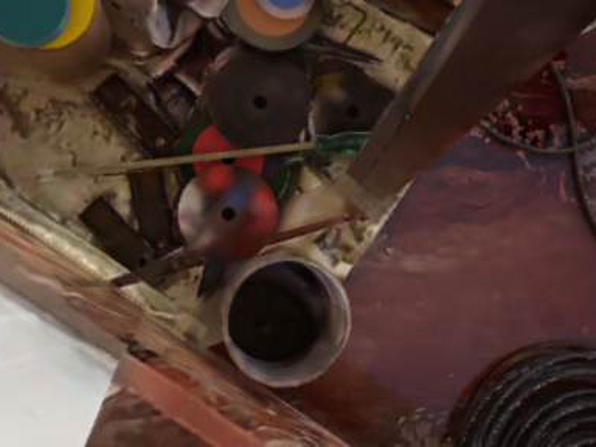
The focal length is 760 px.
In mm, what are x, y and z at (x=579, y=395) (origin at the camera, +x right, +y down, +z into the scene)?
(309, 189, 824)

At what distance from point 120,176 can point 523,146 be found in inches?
16.85

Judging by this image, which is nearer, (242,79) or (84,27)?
(84,27)

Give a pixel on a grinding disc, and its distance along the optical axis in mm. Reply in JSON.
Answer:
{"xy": [253, 87], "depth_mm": 774}

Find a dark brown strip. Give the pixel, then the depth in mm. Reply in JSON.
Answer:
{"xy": [160, 137], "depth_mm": 762}

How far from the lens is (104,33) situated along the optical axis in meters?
0.700

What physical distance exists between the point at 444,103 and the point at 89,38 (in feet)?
1.163

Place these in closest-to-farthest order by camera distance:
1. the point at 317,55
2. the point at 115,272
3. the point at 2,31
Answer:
the point at 2,31
the point at 115,272
the point at 317,55

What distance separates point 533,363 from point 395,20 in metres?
0.394

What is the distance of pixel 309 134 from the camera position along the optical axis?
0.790 metres

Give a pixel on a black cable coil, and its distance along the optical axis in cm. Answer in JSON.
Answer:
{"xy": [481, 432], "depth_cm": 79.2}

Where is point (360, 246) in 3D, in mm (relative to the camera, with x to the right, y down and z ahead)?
(66, 24, 800)

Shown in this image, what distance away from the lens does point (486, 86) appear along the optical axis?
1.173 ft

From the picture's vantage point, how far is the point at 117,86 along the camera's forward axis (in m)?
0.755

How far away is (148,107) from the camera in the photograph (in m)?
0.759

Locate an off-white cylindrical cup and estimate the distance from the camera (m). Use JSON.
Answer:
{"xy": [300, 303], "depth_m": 0.787}

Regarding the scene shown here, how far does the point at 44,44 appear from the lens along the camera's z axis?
2.026ft

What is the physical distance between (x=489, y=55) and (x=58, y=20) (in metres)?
0.398

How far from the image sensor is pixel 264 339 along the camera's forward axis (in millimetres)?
782

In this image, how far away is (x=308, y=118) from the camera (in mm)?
783

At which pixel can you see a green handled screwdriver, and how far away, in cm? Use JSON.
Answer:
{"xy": [348, 148], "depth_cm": 77.0}
